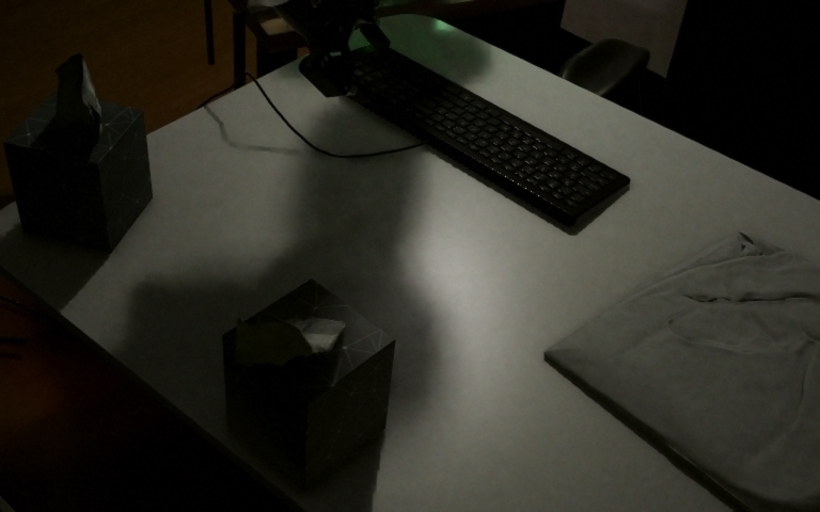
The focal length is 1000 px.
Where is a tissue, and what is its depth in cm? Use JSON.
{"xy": [305, 338], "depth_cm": 75.8}
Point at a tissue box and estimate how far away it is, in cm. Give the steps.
Position in the image: (115, 174)
Opposite edges: (5, 154), (151, 187)
Size in the image = sqrt((151 - 5)^2 + (187 - 154)^2) = 150 px
True size ≈ 16.9 cm
Depth = focal length * true size / size in the image = 1000 * 16.9 / 150 = 112.7 cm
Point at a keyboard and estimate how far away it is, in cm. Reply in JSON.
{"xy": [540, 173], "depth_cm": 125.8}
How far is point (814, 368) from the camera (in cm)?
103.2
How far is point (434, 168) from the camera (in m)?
1.276
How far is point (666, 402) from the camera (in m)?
0.984
